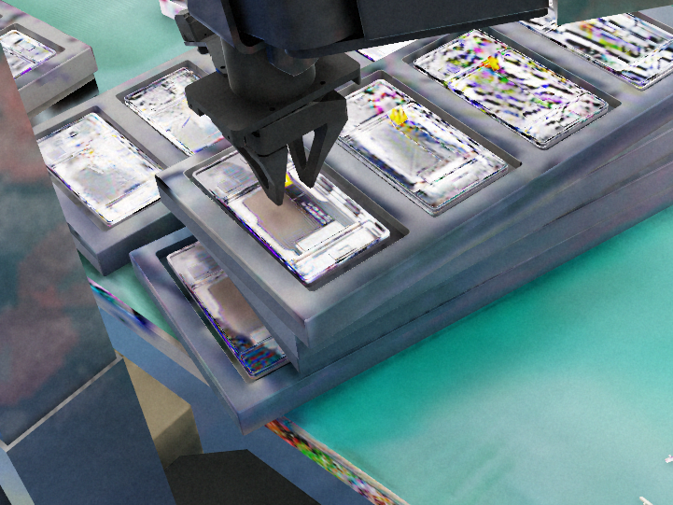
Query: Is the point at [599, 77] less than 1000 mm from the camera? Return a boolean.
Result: true
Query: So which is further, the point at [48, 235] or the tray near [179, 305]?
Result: tray near [179, 305]
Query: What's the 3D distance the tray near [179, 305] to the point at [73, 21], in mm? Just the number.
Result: 509
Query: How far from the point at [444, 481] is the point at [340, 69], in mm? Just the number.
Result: 285
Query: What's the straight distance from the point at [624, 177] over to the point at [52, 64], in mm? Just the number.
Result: 551
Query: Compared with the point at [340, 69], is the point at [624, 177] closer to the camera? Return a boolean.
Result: false
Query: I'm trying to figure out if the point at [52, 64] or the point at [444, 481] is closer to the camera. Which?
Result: point at [444, 481]
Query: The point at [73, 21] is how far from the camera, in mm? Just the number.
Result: 1152
